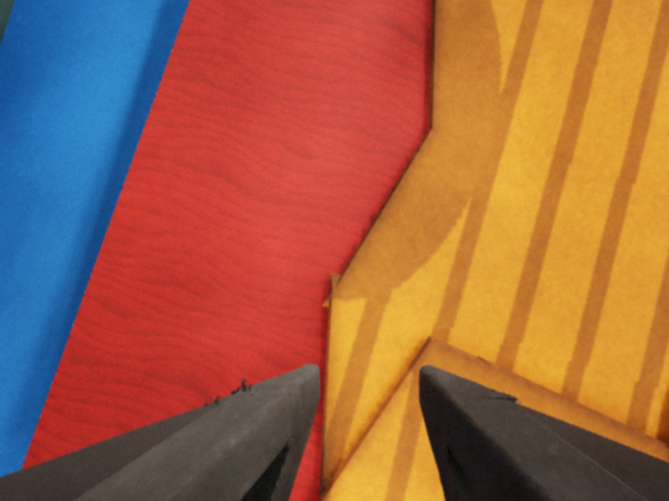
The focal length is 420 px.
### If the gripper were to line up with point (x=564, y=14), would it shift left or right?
right

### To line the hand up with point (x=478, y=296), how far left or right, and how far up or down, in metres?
0.040 right, 0.006 up

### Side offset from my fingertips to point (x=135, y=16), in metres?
0.141 left

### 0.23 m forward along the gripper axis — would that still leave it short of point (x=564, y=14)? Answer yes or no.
No.

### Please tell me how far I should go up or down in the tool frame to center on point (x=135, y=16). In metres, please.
0.125 up

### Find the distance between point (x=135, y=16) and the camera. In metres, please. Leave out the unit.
0.246

